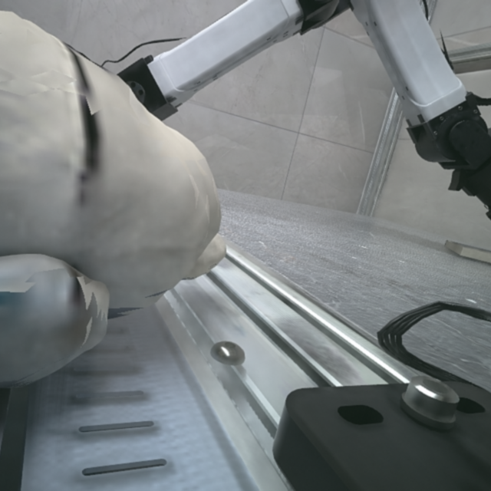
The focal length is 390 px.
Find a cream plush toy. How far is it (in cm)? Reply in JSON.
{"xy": [53, 155], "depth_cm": 7.0}
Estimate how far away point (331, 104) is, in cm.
101.8
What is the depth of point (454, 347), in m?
0.177
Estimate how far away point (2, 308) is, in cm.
6.4
